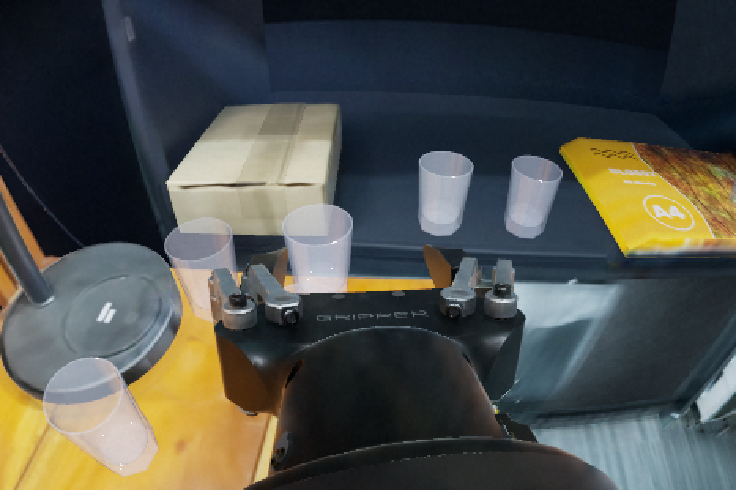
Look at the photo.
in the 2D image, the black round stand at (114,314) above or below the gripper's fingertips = below
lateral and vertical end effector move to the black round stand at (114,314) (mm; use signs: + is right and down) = (-178, 68)
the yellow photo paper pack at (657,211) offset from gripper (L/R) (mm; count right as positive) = 345
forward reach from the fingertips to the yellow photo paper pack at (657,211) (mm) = 141
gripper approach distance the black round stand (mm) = 39
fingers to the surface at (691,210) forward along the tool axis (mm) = 139
